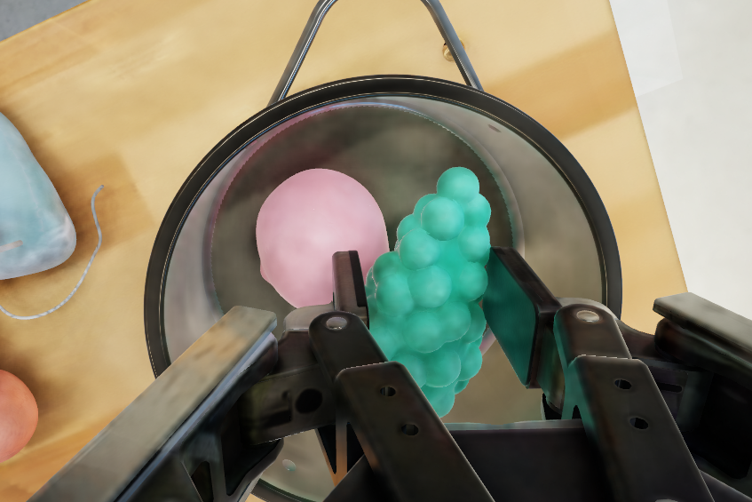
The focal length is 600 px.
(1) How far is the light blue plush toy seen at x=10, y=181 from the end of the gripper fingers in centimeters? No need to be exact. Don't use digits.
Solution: Thirteen centimetres.
